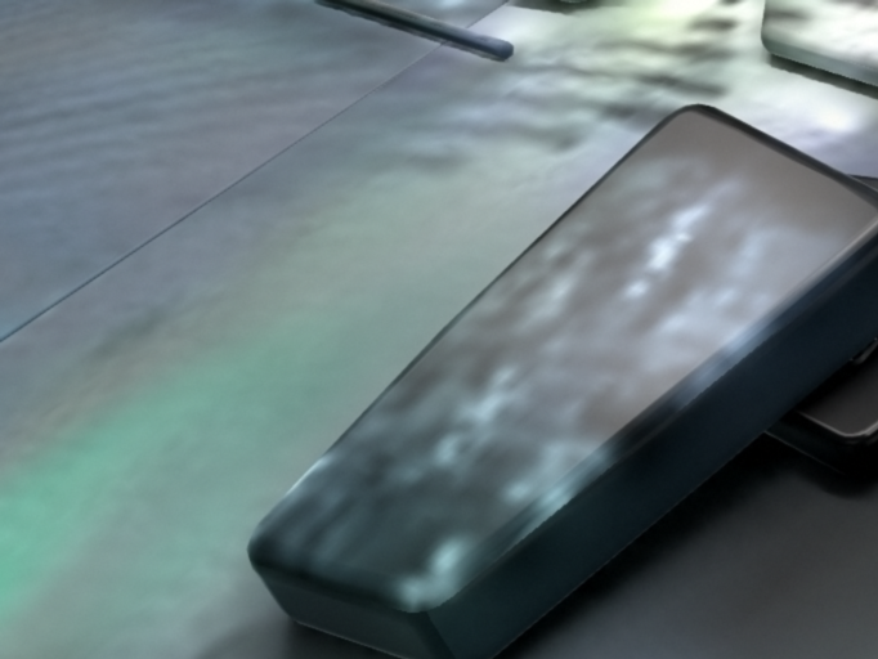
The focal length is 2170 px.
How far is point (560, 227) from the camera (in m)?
0.651
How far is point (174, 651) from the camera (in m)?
0.615
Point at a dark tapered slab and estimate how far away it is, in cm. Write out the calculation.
Pixel: (619, 308)
Edge pixels: (297, 622), (839, 170)
Apparent size = √((839 − 297)² + (622 − 170)²) = 706 px
True size ≈ 19.7 cm
Depth = focal length × true size / apparent size = 2170 × 19.7 / 706 = 60.6 cm
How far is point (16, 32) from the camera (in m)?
1.017
